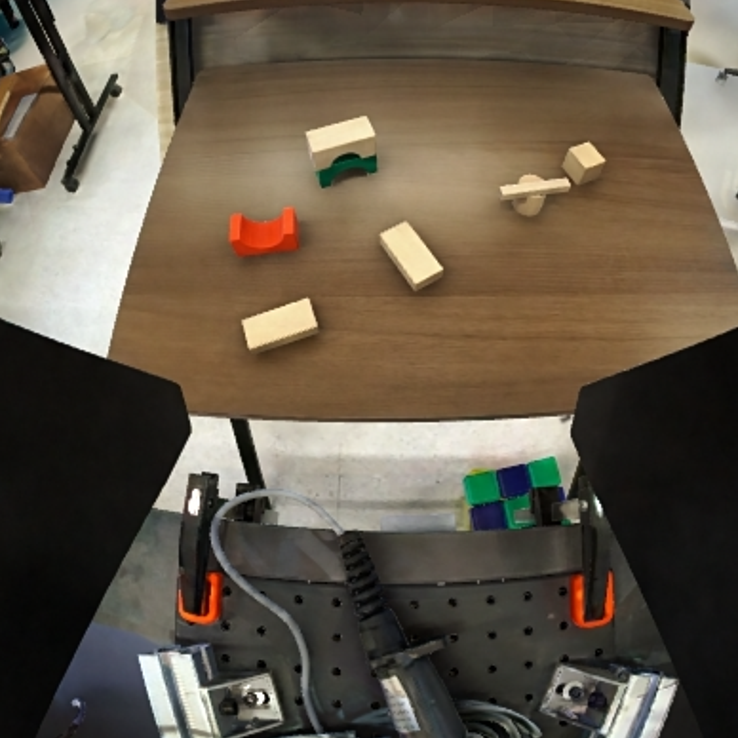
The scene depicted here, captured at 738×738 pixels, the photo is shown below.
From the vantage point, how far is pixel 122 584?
1.079 ft

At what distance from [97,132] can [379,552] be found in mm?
1796

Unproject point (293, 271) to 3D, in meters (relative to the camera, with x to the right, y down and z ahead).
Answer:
(-0.068, -0.087, 0.437)

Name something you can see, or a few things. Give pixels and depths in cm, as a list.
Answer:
- red arch block [248,234]: 43.2 cm
- wood rectangular block [293,328]: 40.1 cm

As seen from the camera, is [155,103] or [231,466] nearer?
[231,466]

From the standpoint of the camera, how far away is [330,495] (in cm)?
105.2

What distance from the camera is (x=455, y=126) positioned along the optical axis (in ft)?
1.600

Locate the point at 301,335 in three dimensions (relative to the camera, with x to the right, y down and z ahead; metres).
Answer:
(-0.056, -0.027, 0.408)

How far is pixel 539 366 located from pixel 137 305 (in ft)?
1.205

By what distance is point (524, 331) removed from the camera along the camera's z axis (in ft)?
1.331

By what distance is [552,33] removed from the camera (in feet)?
1.635

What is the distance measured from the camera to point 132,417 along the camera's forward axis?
72 millimetres

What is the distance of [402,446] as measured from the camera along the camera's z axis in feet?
3.545

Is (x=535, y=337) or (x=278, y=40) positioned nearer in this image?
(x=535, y=337)

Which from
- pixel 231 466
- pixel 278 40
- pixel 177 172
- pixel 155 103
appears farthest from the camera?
pixel 155 103

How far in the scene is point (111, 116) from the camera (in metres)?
1.495

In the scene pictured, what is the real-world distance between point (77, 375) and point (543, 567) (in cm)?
34.0

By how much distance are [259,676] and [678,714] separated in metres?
0.308
